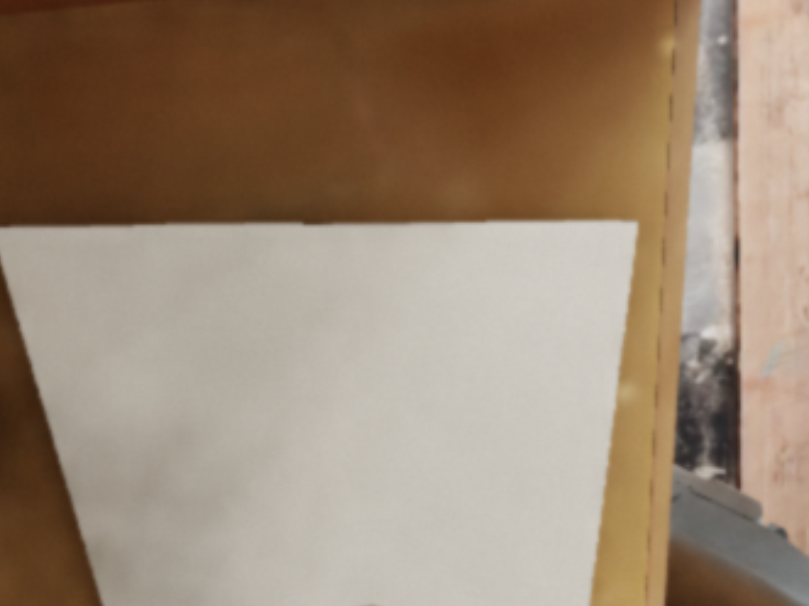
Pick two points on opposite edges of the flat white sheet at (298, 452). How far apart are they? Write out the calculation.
Physical size ~ 13.6 cm
Edge pixels: (59, 454), (608, 450)
Apparent size = sqrt((608 - 59)**2 + (454 - 450)**2) = 549 px
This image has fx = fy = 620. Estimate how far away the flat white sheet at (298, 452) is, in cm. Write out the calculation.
Distance = focal length * physical size / apparent size = 620 * 13.6 / 549 = 15.4 cm
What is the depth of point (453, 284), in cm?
14.2
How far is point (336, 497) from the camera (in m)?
0.157
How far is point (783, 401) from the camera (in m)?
1.002
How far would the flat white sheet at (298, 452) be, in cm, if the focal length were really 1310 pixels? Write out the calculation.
Distance = focal length * physical size / apparent size = 1310 * 13.6 / 549 = 32.5 cm
